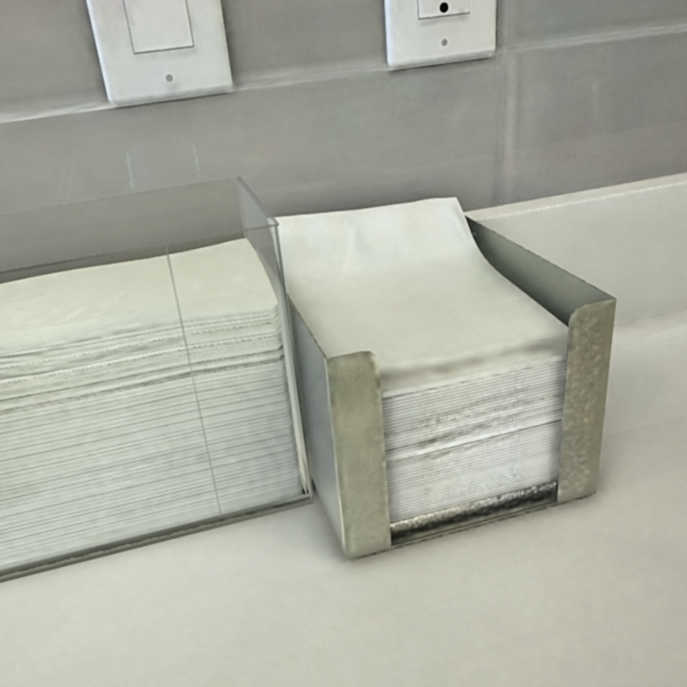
Question: Estimate how far the clear napkin holder located at (178,351) lies from the grey napkin holder located at (354,378) in the physical scene.
Answer: 8.5 centimeters

Question: What's the distance from my viewpoint to the grey napkin holder located at (354,378)?
Answer: 28.8 centimeters

Question: Say the depth of the clear napkin holder located at (178,351).
Answer: 31.2 centimeters

